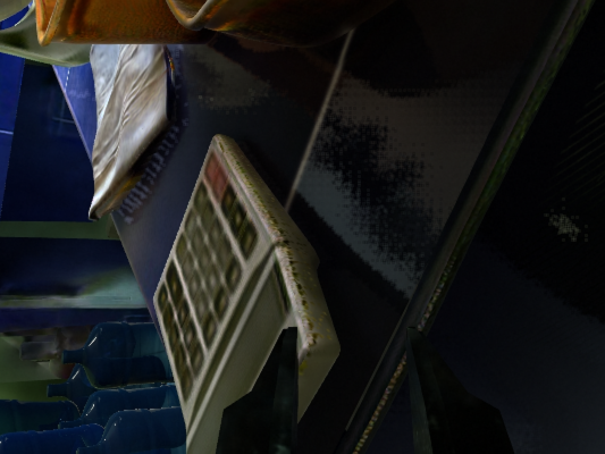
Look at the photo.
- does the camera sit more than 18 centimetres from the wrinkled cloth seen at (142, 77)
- yes
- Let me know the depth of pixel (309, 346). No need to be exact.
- approx. 18 centimetres
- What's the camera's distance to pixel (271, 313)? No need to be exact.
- approx. 21 centimetres
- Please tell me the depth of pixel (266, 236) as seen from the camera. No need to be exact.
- approx. 24 centimetres
